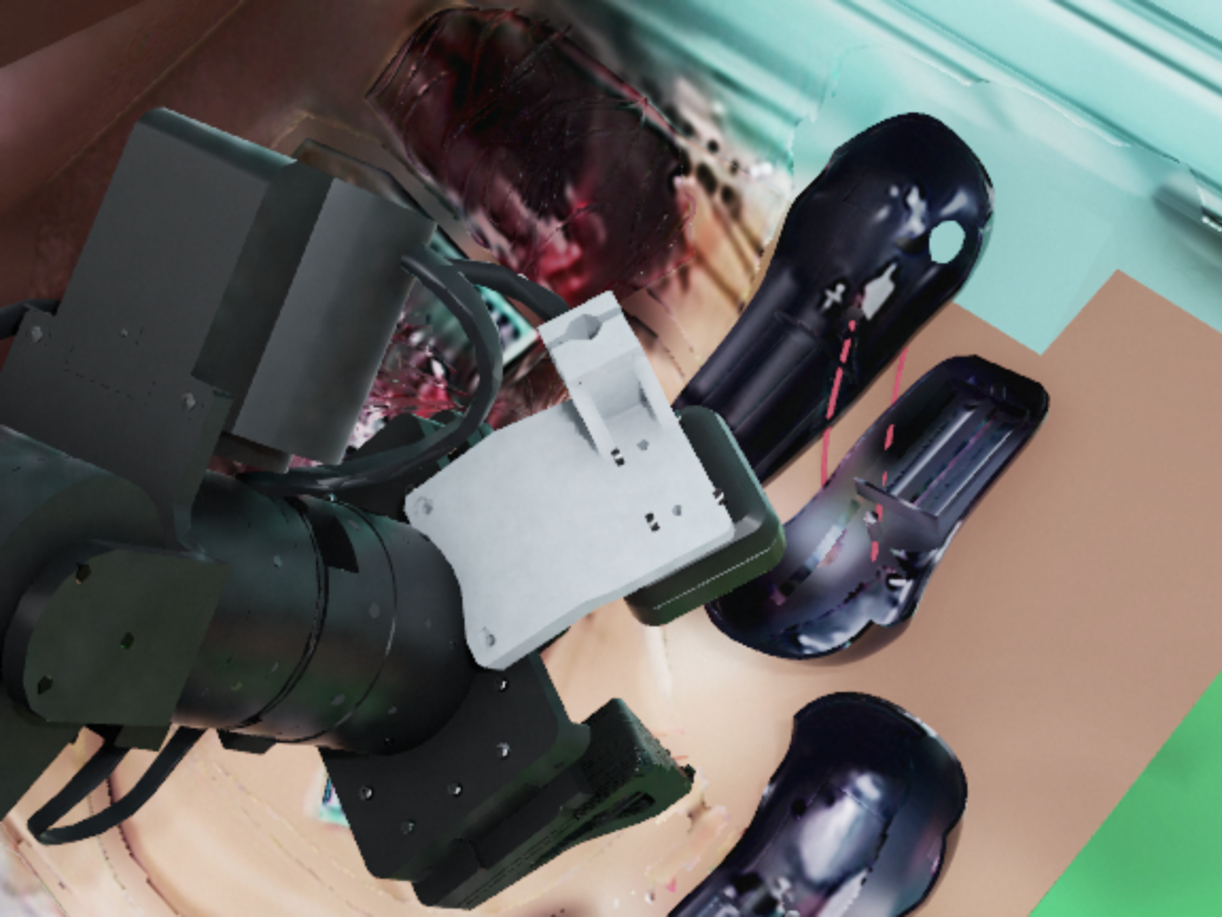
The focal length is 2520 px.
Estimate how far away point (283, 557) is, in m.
0.554
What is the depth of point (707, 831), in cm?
83.4
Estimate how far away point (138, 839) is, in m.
0.864
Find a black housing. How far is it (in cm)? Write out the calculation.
Location: (841, 586)
Endpoints: (773, 657), (1002, 367)
Size in pixels = sqrt((1002 - 773)^2 + (657 - 367)^2) = 370 px
True size: about 13.4 cm
Depth = focal length * true size / size in pixels = 2520 * 13.4 / 370 = 91.3 cm
